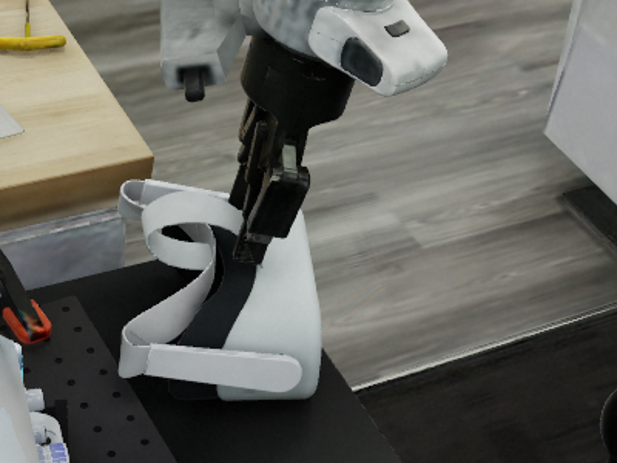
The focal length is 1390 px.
From the viewpoint of this photo, the small hex key at (x=0, y=43) is 1.325 meters away.
For the clamp at (x=30, y=317) versus the point at (x=230, y=22), closer to the camera is the point at (x=230, y=22).
distance from the point at (x=472, y=386) to the clamp at (x=30, y=317) is roughly 1.324 meters
The point at (x=472, y=386) is farther from the camera than the headset at (x=236, y=358) by 1.298 meters.
From where the picture was taken, the point at (x=574, y=6) is about 2.563 meters away.
Looking through the camera, the point at (x=8, y=402) is about 0.820 meters away.
From where the picture was taken, the point at (x=549, y=434) is about 2.188 meters away.
The point at (x=344, y=383) lies at roughly 1.050 meters from the camera.
